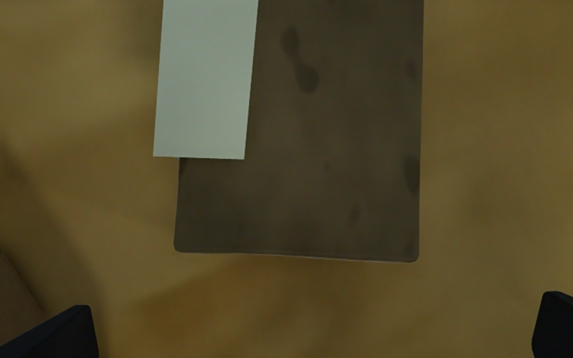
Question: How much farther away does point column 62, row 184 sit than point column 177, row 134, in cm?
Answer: 7.7 centimeters.

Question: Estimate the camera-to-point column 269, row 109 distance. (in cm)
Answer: 16.1 centimeters.

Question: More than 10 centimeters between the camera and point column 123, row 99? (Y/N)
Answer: Y.

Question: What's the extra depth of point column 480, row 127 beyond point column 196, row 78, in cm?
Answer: 7.8 centimeters.

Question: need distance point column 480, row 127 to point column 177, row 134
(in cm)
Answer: 13.9 centimeters.

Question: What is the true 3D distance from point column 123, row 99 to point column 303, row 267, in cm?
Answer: 10.5 centimeters.

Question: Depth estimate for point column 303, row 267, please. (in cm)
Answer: 23.2 centimeters.

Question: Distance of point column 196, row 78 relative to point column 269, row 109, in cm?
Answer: 2.3 centimeters.

